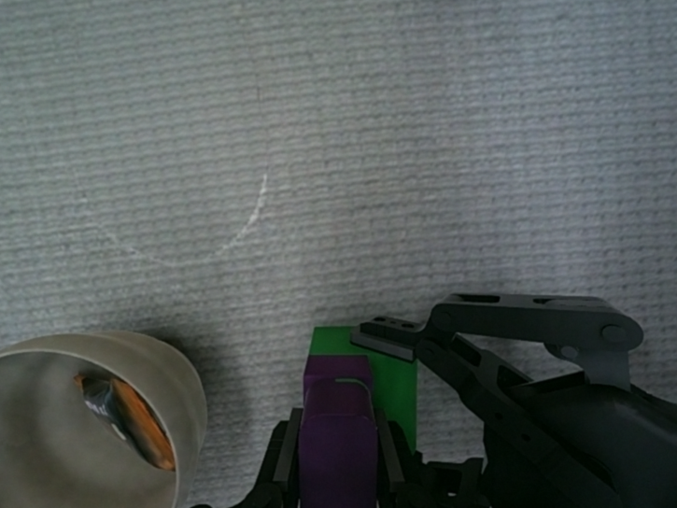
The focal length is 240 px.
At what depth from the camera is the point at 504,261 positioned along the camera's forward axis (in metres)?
0.157

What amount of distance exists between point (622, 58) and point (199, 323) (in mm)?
312

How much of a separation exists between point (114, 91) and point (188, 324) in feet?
0.496

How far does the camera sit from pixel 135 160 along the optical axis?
150 mm

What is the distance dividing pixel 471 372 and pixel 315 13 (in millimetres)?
208

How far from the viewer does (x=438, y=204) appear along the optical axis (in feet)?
0.505

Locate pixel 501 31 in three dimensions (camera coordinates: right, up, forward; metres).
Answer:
(0.098, 0.134, 0.147)

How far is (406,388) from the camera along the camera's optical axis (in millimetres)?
126

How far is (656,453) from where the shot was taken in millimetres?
70

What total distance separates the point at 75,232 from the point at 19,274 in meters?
0.047

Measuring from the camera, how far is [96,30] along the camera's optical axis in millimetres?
144

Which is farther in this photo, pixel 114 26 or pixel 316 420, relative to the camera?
pixel 114 26

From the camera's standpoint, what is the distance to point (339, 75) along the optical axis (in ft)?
0.484

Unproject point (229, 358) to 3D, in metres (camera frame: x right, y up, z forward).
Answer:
(-0.073, -0.070, 0.160)

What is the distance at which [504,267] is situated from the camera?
15.7 cm

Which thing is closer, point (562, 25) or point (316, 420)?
point (316, 420)
